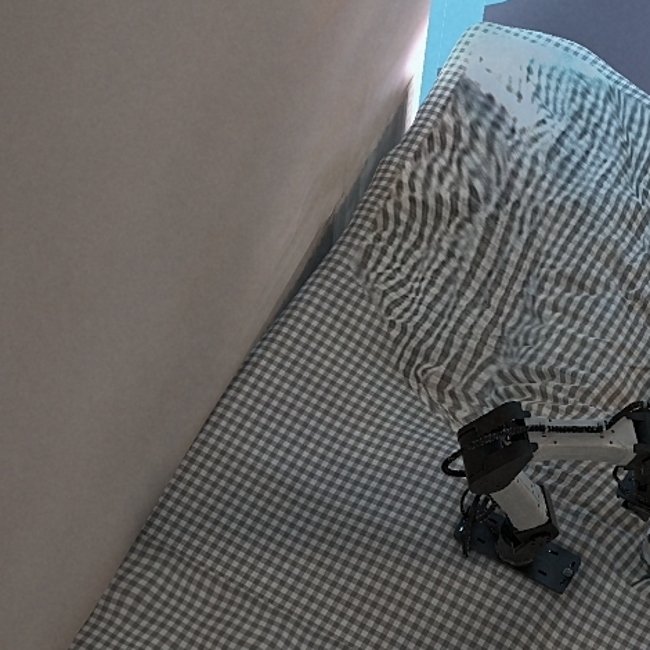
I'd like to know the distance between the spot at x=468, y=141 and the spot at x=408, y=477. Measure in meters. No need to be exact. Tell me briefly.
Straight line: 0.7 m.

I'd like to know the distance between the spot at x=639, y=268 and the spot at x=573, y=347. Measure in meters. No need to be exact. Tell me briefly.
Straight line: 0.2 m.

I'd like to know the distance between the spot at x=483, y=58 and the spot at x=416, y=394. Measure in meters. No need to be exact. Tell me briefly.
Straight line: 0.7 m.

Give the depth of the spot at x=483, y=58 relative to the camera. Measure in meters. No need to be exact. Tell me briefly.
4.8 m, roughly.

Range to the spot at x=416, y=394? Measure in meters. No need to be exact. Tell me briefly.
Depth: 4.5 m.

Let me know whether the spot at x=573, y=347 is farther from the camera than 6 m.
no

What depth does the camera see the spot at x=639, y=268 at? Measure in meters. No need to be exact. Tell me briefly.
4.6 m from the camera.

